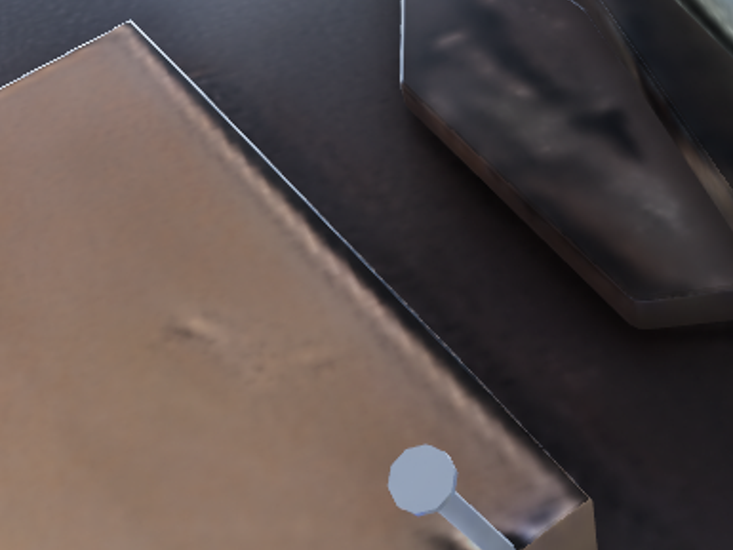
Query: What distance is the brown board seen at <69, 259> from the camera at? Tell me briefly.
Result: About 23.2 cm.
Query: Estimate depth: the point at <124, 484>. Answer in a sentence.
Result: I'd estimate 20.3 cm.
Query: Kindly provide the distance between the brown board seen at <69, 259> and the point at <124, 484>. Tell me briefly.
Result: Looks like 4.3 cm.
